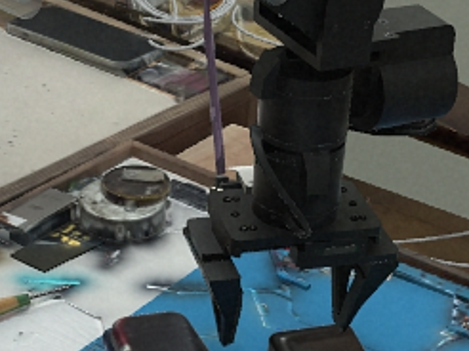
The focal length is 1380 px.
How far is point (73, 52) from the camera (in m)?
1.406
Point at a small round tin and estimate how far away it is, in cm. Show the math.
Position in the image: (126, 182)
Endpoints: (101, 185), (169, 185)
Span in the image = 169 − 101 = 68 px
True span ≈ 5.6 cm
Depth = focal length × true span ÷ span in the image = 1380 × 5.6 ÷ 68 = 113.6 cm
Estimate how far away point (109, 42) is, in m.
1.433
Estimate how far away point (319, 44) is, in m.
0.796
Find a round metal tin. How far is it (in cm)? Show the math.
Position in the image: (96, 210)
Endpoints: (78, 201), (161, 228)
Span in the image = √((161 − 78)² + (228 − 201)²) = 87 px
True span ≈ 7.1 cm
Depth = focal length × true span ÷ span in the image = 1380 × 7.1 ÷ 87 = 112.6 cm
